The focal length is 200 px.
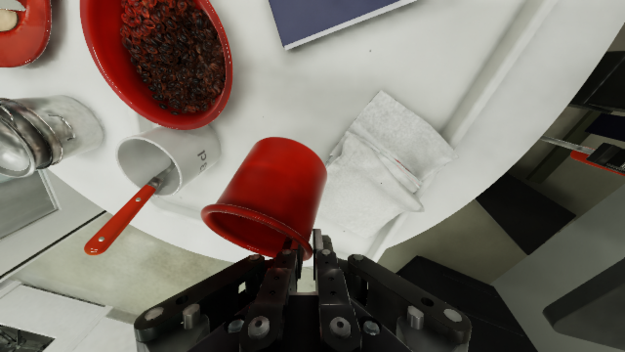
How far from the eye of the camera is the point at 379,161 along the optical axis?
28.8cm

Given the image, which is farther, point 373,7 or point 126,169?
point 126,169

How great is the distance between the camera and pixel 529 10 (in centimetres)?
20.1

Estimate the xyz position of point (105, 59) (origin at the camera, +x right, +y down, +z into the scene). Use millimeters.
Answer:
(-236, -133, 228)

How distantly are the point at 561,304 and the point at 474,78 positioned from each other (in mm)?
284

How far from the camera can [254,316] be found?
0.067 m

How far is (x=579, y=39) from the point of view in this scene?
0.222 metres

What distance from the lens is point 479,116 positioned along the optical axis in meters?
0.270

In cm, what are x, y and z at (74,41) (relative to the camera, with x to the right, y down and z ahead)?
(-32.7, -18.5, 27.5)

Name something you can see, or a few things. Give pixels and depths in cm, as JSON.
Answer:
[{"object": "red mug", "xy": [288, 175], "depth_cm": 15.0}, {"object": "red bowl", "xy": [118, 66], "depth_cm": 23.9}, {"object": "metal pot", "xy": [53, 149], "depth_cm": 27.4}, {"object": "white cloth", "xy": [358, 189], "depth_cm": 31.2}]

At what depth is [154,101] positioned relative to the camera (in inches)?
10.28

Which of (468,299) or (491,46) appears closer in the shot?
(491,46)

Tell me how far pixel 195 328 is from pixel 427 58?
0.317 m

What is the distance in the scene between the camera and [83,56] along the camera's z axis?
0.928 ft

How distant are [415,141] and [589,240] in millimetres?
1610

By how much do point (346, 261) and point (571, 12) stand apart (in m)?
0.353

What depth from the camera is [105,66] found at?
22.9cm

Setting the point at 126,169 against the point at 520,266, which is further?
the point at 520,266
